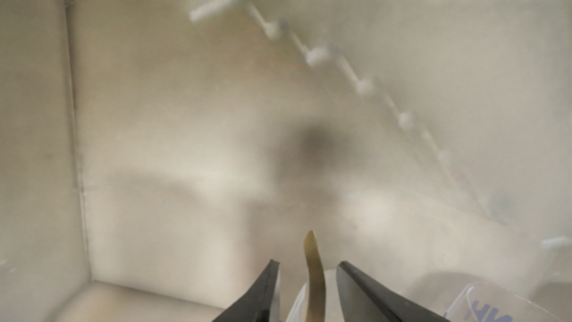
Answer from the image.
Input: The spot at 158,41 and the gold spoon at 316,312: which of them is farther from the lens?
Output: The spot at 158,41
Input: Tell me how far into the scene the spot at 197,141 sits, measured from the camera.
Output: 13.3 cm
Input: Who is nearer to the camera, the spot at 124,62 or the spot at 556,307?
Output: The spot at 124,62
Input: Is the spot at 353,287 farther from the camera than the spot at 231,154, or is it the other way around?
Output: The spot at 231,154
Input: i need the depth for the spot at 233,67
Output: 11.7 cm
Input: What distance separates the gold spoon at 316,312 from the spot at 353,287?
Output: 2.2 cm
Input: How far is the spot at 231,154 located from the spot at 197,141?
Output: 2.3 cm
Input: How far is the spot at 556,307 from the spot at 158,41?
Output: 33.0 cm
